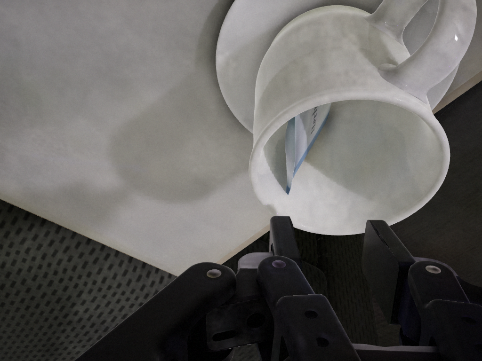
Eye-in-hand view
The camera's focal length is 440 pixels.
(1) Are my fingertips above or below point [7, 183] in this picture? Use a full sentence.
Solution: In the picture, the fingertips are below point [7, 183].
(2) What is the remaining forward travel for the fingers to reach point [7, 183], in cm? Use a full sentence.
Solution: The remaining forward travel before the fingers are even with point [7, 183] is 19.3 centimeters.
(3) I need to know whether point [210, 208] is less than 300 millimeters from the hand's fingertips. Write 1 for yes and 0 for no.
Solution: 1
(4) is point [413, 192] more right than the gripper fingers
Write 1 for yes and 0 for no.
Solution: 1
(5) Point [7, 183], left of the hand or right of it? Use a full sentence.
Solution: To line up with point [7, 183], the gripper must shift left.
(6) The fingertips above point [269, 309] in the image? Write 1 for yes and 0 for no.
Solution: 1.
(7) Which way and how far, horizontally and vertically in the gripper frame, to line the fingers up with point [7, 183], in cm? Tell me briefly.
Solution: You'd move 23.5 centimeters left and 4.3 centimeters down.
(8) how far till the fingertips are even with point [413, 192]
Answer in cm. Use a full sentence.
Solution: Looking down the gripper's axis, the fingertips are behind point [413, 192] by 4.4 centimeters.
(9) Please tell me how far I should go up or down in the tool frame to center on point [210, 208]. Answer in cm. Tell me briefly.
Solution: It's 6.6 centimeters down.
